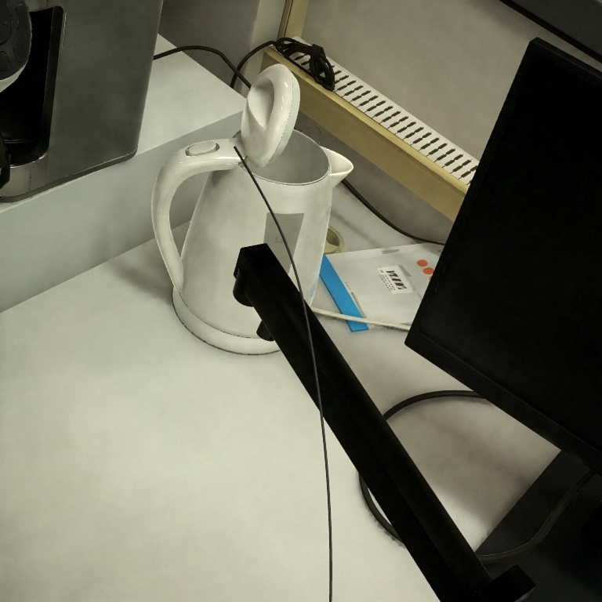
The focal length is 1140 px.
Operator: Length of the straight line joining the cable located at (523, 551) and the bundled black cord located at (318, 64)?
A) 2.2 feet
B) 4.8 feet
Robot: A
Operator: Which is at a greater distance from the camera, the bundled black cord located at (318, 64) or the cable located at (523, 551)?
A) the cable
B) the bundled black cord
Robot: B
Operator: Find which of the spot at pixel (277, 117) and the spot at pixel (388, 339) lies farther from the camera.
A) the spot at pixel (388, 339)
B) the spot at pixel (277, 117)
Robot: A
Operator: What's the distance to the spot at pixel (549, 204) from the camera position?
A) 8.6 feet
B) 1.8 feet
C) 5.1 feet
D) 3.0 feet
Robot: D
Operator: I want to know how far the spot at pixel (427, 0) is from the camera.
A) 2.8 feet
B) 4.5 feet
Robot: B
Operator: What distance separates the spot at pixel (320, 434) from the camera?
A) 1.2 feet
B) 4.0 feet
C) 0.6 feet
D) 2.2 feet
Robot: B
